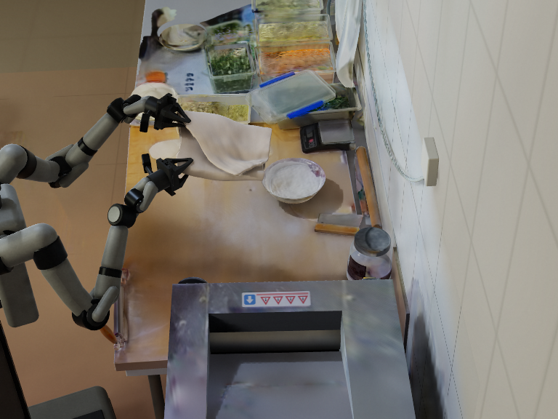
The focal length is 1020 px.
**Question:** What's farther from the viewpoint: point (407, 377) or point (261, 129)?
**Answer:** Point (261, 129)

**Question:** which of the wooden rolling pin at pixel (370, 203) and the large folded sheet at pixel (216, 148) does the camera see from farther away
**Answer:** The wooden rolling pin

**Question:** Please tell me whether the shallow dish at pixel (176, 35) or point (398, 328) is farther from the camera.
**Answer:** The shallow dish at pixel (176, 35)

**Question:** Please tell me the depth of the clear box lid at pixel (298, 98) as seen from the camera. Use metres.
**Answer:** 3.86 meters

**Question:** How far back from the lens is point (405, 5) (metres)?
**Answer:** 2.83 meters

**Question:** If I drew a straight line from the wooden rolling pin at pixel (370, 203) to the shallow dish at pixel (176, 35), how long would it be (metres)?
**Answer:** 1.34 meters

